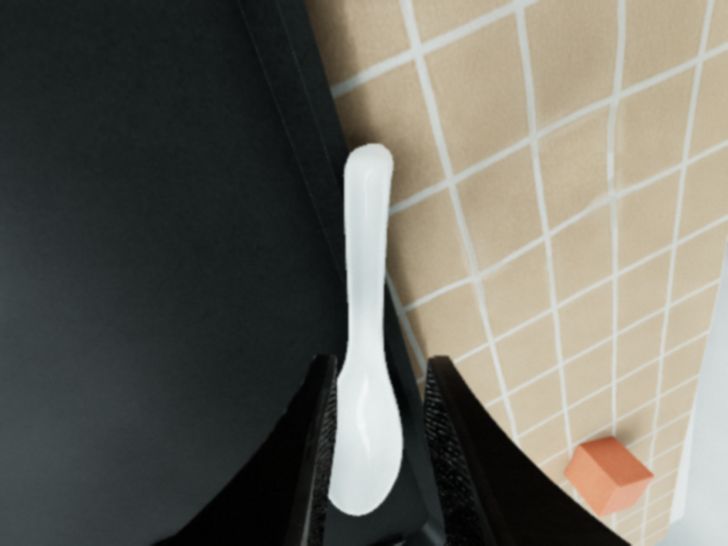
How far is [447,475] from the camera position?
0.314ft

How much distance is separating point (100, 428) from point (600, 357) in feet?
0.867

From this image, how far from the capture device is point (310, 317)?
0.513 ft

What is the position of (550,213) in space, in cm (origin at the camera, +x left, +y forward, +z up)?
(-8.4, 17.5, 2.7)

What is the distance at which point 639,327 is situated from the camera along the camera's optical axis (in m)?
0.237

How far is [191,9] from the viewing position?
0.100 m

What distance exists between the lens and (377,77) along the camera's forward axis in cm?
12.5

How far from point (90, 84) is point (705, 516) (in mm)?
645

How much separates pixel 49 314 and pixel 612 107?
0.221 metres

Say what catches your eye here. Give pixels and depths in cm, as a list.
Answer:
- orange cube (622,486): 25.6 cm
- white spoon (366,223): 12.5 cm

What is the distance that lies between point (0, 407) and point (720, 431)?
0.478m

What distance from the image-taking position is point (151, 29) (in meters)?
0.099

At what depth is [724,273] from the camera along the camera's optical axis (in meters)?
0.242

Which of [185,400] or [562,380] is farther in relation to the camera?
[562,380]

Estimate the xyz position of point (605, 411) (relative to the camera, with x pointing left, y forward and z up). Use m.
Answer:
(-0.170, 0.273, -0.098)

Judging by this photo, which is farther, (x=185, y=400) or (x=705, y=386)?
(x=705, y=386)

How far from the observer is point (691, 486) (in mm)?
423

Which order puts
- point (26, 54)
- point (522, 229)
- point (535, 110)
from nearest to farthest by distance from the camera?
point (26, 54) < point (535, 110) < point (522, 229)
